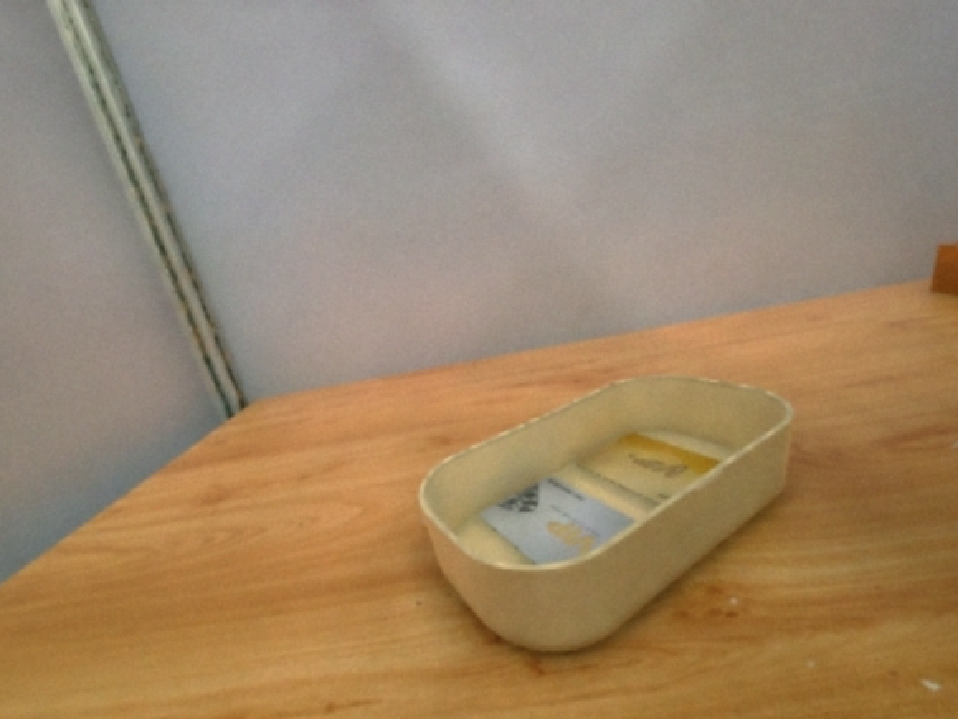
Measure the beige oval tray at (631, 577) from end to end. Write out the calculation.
Physical size ≈ 16.4 cm
Opposite edges: (450, 581), (790, 428)
Size in pixels = √((790 - 450)² + (581 - 428)²) = 373 px
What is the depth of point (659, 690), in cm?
13.7
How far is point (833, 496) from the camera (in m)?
0.20
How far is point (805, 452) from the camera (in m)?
0.24
